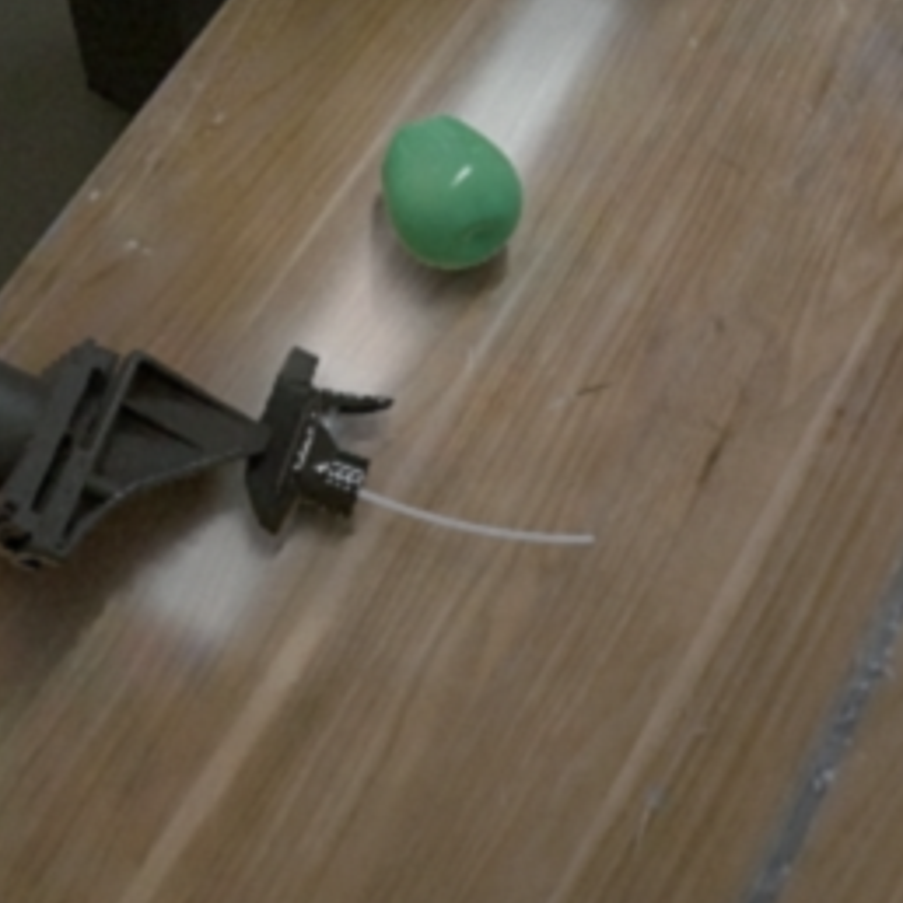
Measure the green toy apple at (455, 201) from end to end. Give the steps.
Actual size ≈ 7.6 cm
Edge pixels: (434, 117), (471, 265)
Size in pixels = √((471 − 434)² + (265 − 117)²) = 153 px
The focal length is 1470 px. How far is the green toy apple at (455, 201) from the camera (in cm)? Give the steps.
Distance from the camera = focal length × actual size ÷ size in pixels = 1470 × 7.6 ÷ 153 = 73.0 cm
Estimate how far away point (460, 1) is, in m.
0.819
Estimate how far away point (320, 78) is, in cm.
79.2
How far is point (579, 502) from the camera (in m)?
0.762
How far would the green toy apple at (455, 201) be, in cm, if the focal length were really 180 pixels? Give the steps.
Distance from the camera = focal length × actual size ÷ size in pixels = 180 × 7.6 ÷ 153 = 8.9 cm
